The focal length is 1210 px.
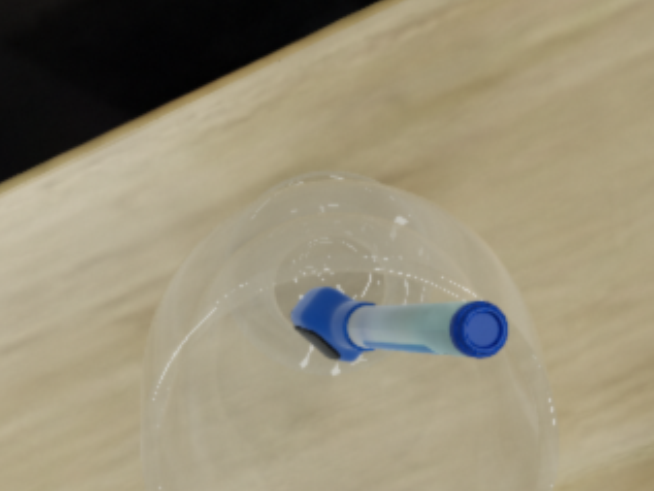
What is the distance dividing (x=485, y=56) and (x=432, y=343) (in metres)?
0.148

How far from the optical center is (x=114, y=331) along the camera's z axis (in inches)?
14.12

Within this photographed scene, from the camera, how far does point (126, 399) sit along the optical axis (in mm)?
364

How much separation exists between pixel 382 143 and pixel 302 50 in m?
0.035

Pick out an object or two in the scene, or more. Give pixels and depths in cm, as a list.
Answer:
- marker [485, 333]: 20.2 cm

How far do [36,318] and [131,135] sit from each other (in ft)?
0.206

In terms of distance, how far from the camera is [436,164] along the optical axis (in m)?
0.350

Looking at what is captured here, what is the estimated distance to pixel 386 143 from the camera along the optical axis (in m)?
0.348

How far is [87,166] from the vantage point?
1.138 ft

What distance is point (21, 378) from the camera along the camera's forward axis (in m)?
0.361

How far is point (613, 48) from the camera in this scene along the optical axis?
1.128ft

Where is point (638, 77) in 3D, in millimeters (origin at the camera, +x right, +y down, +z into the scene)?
(86, -46, 346)

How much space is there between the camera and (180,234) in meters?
0.352

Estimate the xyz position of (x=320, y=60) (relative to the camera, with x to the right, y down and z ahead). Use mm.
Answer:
(-2, -51, 342)
